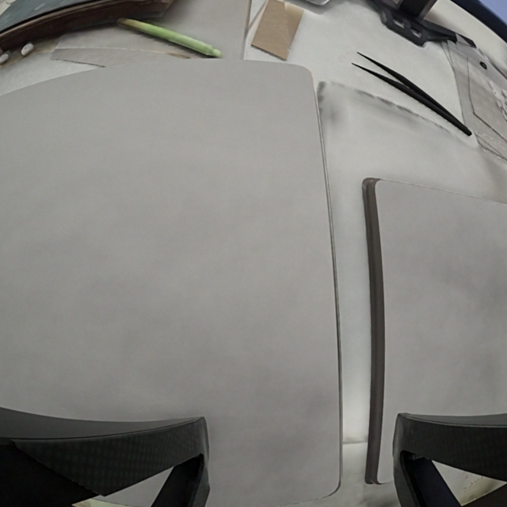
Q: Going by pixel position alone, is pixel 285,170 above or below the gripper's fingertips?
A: above
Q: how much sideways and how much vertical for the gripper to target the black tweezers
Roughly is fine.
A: 15 centimeters right; 20 centimeters up
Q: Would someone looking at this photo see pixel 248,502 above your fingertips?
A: no
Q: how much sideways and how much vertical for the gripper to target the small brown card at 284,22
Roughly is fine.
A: 1 centimeter left; 28 centimeters up
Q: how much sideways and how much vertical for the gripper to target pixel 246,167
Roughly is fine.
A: 2 centimeters left; 9 centimeters up
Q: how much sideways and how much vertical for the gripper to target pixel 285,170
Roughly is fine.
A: 0 centimeters left; 9 centimeters up
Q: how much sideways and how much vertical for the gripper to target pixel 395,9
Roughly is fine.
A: 14 centimeters right; 39 centimeters up
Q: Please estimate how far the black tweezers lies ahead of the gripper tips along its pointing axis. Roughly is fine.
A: 12 centimeters
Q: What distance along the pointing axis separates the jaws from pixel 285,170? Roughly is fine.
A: 3 centimeters
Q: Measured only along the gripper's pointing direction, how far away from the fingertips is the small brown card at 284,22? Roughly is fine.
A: 10 centimeters
